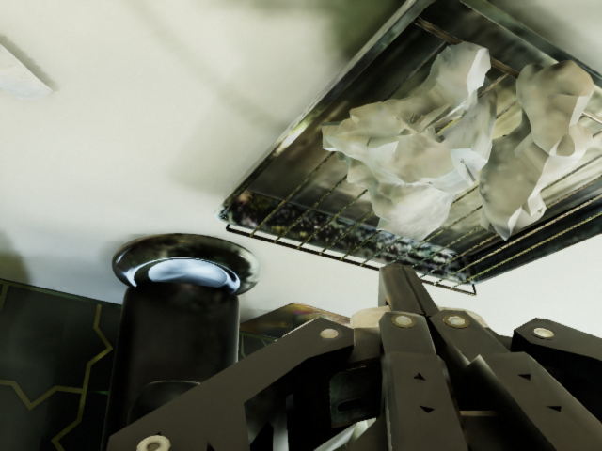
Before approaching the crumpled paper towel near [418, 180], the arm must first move 0.036 meters to the right and 0.011 meters up.
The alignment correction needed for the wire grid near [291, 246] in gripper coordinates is 0.032 meters to the left and 0.076 meters down.
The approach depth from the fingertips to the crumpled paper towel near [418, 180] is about 0.119 meters.
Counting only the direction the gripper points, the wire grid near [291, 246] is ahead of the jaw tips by 0.262 meters.
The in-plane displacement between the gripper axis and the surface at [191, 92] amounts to 0.093 meters to the left and 0.055 meters up.
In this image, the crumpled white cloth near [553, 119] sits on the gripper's right.
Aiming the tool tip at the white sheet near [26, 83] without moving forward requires 0.180 meters to the left and 0.062 meters up.
